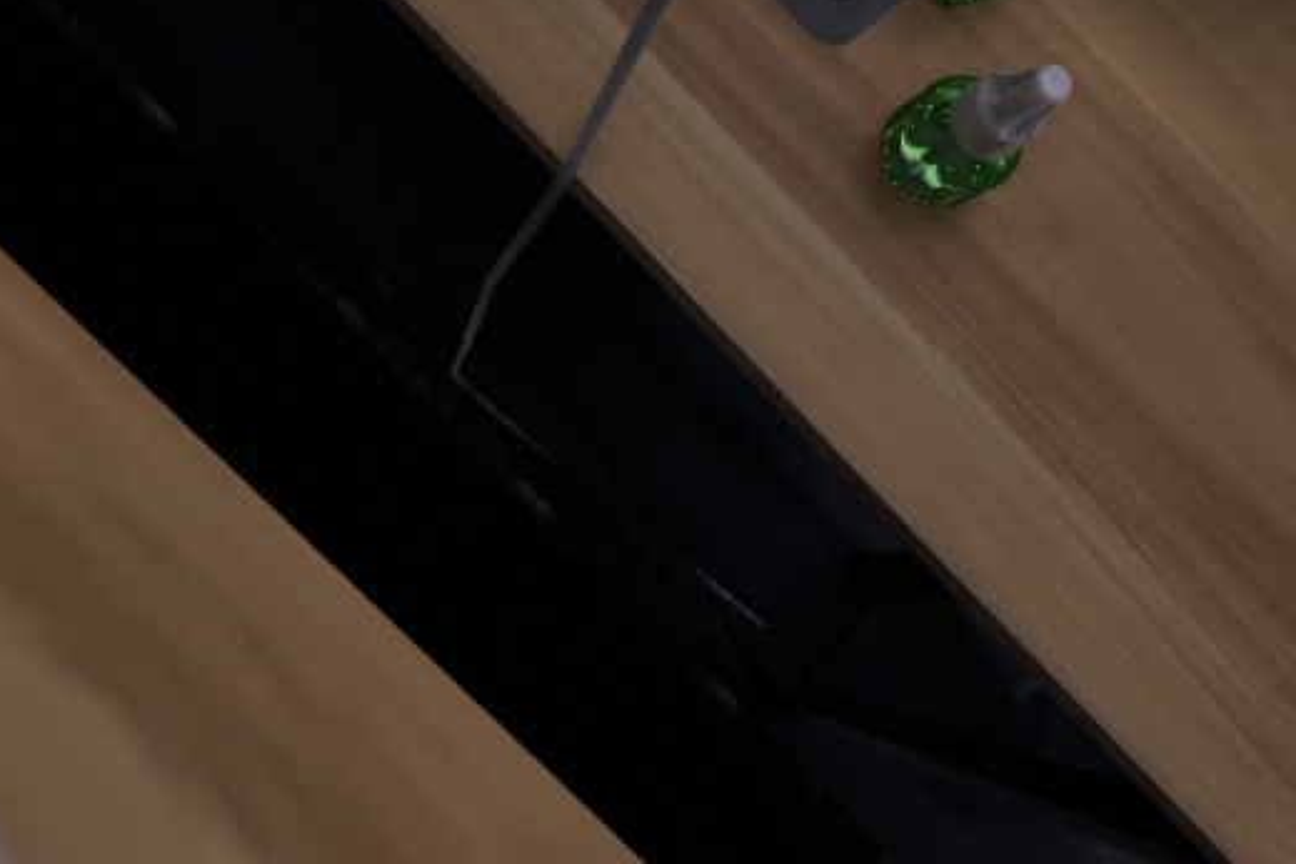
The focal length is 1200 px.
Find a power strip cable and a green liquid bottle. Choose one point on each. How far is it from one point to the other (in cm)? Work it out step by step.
Power strip cable: at (618, 81), depth ≈ 36.5 cm
Green liquid bottle: at (907, 163), depth ≈ 45.0 cm
Gap across the image ≈ 11.8 cm
Depth gap = 45.0 - 36.5 = 8.5 cm
Total distance = √(gap across the image² + depth gap²) = √(11.8² + 8.5²) = 14.5 cm
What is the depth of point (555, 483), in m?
1.128
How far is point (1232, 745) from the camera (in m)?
0.460
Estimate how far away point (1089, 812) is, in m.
0.617
